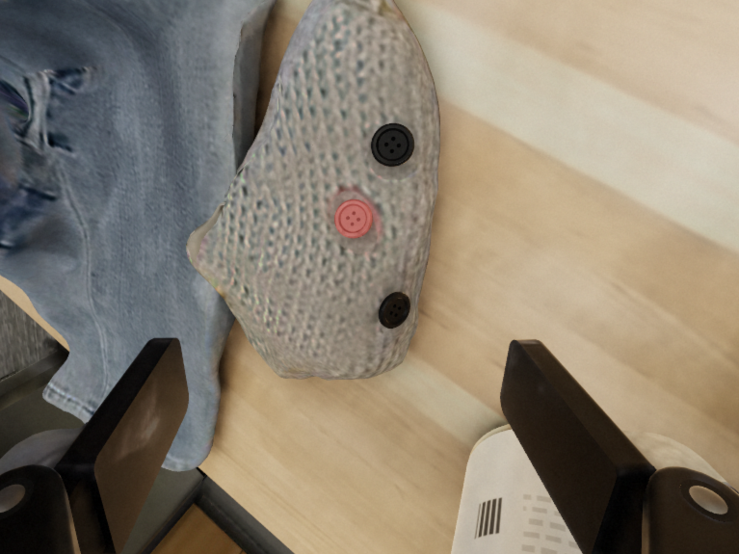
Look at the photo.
What depth would a depth sensor at the camera report for pixel <708, 379>?
Approx. 141mm
Pixel <708, 379> - right of the hand or not? Return a boolean.
True
What is the forward (approach-axis) distance from the jaw tips to pixel <482, 508>?
Approx. 6mm
Is the gripper currently to the right of pixel <482, 508>, so that it must move left? Return a boolean.
False
Quick one: in the hand's frame, is pixel <708, 379> up or down from the tool line, and how far?
Down: 29mm
